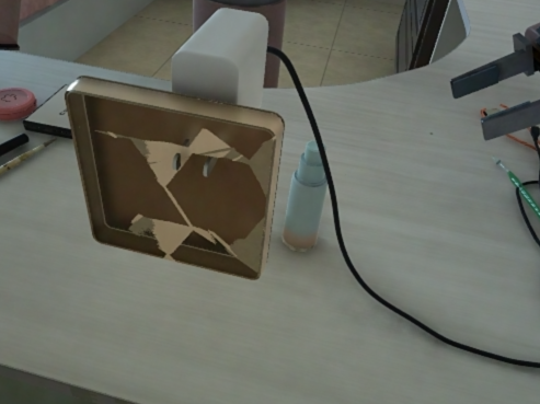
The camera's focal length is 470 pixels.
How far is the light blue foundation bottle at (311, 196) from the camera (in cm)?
43.1
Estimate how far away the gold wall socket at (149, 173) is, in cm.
20.6
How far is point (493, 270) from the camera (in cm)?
46.0
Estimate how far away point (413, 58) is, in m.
1.820
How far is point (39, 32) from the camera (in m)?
2.054
